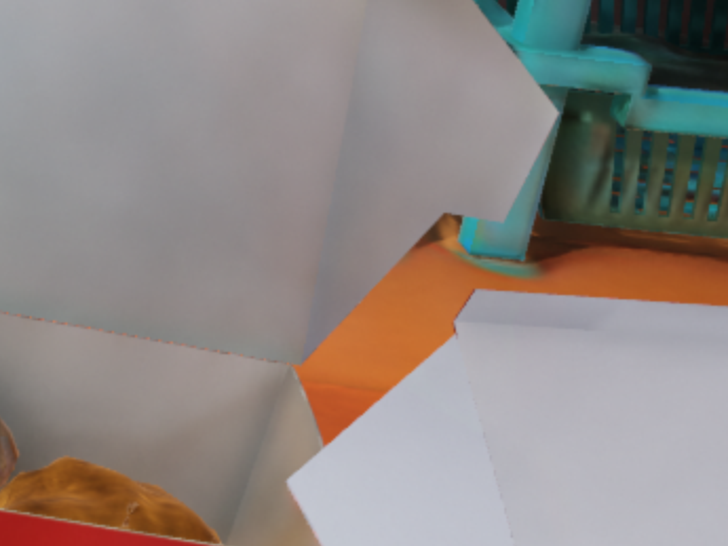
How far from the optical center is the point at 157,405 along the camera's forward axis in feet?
4.06

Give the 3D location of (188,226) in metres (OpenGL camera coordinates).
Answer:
(-0.040, 0.010, -1.235)

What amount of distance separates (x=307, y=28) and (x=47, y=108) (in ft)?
0.20

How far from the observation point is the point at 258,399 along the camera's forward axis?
1242 millimetres

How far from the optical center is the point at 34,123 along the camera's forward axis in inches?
48.25

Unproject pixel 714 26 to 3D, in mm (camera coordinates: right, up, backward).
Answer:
(108, 76, -1691)

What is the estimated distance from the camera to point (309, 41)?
1.23 metres

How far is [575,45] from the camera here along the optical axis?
59.00 inches

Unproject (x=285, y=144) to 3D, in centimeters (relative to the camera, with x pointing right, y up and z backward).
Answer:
(-1.8, 2.9, -123.5)

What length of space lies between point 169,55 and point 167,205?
3.4 cm

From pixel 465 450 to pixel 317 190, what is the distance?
0.15 m

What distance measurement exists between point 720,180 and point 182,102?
400 millimetres

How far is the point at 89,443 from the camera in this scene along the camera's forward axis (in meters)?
1.24

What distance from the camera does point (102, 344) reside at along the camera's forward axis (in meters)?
1.23

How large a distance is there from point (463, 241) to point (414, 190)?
28.5 centimetres

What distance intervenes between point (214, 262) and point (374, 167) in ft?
0.14

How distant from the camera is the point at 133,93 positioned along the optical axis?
1229 mm

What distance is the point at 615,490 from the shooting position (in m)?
1.12
